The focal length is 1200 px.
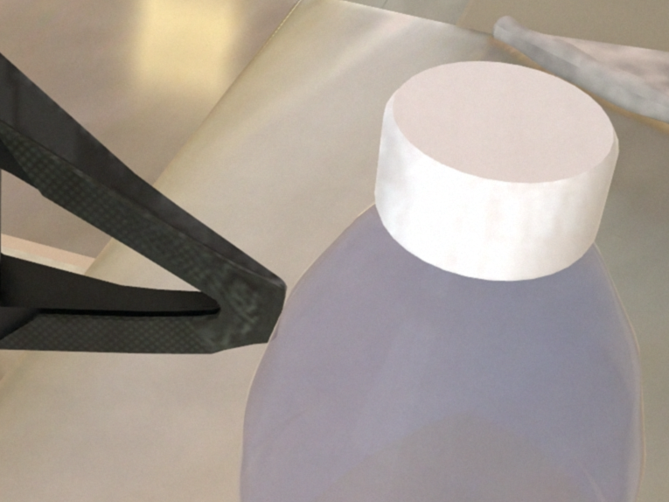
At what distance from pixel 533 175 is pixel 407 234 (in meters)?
0.018

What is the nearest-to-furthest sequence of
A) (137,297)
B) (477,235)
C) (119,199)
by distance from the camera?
(477,235) → (119,199) → (137,297)

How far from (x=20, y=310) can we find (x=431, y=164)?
4.96 inches

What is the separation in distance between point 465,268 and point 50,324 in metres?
0.117

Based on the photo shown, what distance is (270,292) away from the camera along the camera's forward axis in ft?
0.740

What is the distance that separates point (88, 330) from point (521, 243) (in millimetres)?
118

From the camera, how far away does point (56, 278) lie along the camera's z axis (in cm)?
24.7

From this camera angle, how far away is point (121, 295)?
239 millimetres

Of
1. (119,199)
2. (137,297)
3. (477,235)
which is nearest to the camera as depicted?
(477,235)

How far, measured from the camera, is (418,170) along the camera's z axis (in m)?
0.143

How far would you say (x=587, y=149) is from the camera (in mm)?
146

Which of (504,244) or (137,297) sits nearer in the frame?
(504,244)

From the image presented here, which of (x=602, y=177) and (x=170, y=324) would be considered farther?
(x=170, y=324)

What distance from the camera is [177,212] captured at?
0.223 meters

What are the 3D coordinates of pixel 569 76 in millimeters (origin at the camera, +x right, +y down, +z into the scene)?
(103, -76, 520)

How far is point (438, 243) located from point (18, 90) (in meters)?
0.106

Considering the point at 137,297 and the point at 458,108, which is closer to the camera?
the point at 458,108

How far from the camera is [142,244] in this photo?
22.2 centimetres

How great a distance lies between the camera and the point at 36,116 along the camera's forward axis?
0.219m

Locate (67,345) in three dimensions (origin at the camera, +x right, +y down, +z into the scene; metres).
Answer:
(-0.053, 0.019, 0.241)

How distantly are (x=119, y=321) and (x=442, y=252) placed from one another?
0.342 feet

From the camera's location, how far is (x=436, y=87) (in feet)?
0.506

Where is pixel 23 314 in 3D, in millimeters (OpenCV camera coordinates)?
(-62, 13, 242)
